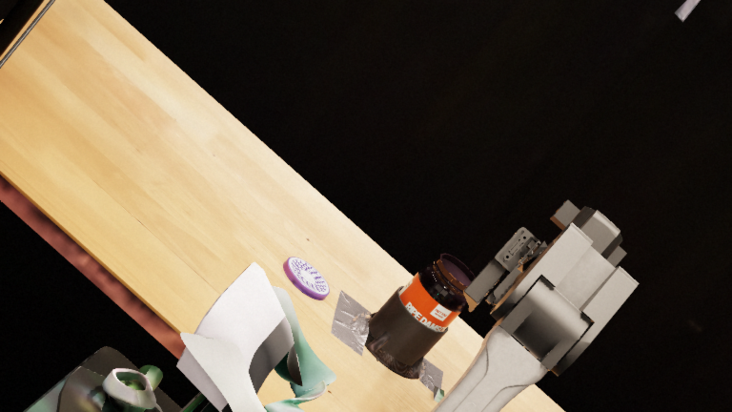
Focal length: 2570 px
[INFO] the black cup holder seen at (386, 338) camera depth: 3.09 m.
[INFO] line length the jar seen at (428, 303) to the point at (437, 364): 0.15 m.
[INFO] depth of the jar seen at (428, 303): 3.07 m.
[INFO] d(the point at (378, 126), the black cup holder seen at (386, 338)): 0.56 m.
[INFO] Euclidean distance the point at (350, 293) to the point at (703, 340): 0.63 m.
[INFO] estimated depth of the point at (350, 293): 3.18 m.
